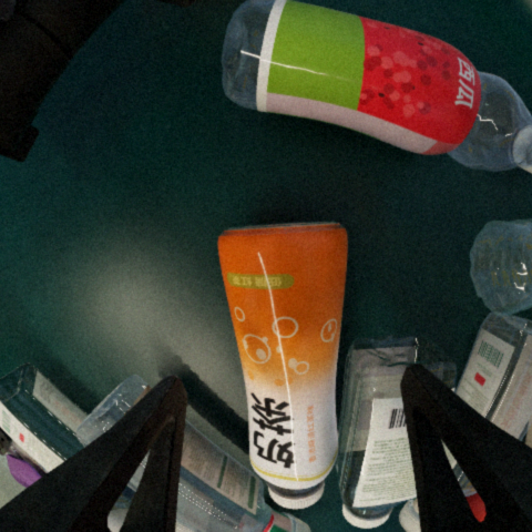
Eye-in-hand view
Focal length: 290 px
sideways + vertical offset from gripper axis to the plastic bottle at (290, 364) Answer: Left 0.1 cm and down 1.5 cm
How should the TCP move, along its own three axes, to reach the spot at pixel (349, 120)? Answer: Right 2.7 cm, up 8.0 cm and forward 8.3 cm
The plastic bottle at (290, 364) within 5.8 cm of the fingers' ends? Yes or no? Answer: Yes
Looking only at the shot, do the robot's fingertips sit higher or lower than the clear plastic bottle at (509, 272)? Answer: Lower
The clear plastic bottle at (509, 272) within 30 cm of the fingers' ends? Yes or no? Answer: Yes
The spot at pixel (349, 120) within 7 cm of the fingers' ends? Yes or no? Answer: No
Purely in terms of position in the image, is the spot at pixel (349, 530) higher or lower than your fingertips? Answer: Lower
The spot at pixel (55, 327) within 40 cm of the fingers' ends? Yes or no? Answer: Yes
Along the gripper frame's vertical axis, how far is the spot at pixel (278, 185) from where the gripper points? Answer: Up 3.9 cm
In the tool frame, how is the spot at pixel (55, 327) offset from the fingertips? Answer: Left 18.3 cm, down 5.2 cm and forward 7.3 cm
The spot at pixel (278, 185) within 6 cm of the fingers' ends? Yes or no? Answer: No
